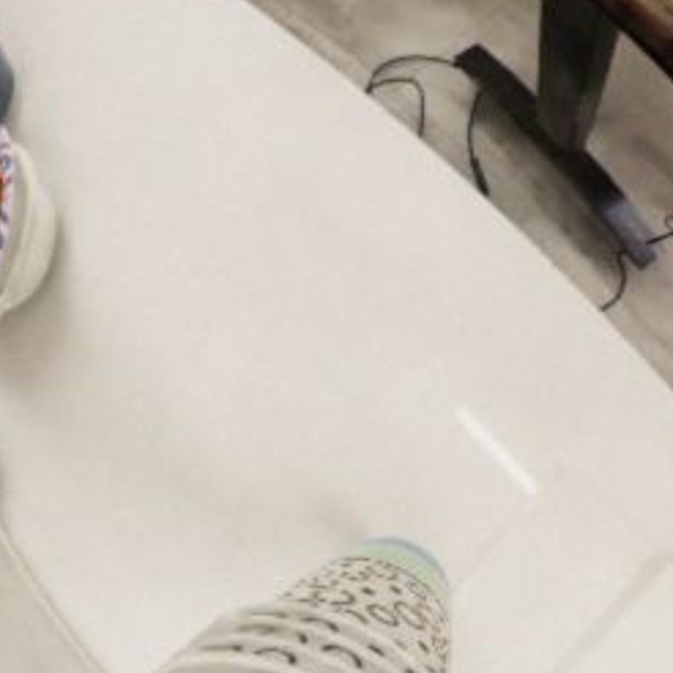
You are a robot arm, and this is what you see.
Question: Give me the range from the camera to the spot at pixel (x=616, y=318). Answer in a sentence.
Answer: The distance from the camera to the spot at pixel (x=616, y=318) is 1.019 meters.

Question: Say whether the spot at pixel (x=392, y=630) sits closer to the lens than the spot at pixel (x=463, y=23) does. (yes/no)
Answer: yes

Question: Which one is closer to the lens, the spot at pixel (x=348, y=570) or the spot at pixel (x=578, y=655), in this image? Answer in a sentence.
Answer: Of the spot at pixel (x=348, y=570) and the spot at pixel (x=578, y=655), the camera is closer to the spot at pixel (x=348, y=570).

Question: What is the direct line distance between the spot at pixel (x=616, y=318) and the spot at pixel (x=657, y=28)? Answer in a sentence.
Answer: The spot at pixel (x=616, y=318) and the spot at pixel (x=657, y=28) are 0.762 meters apart.

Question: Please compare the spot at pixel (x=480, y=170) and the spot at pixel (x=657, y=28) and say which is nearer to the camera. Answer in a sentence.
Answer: Of the spot at pixel (x=480, y=170) and the spot at pixel (x=657, y=28), the camera is closer to the spot at pixel (x=657, y=28).

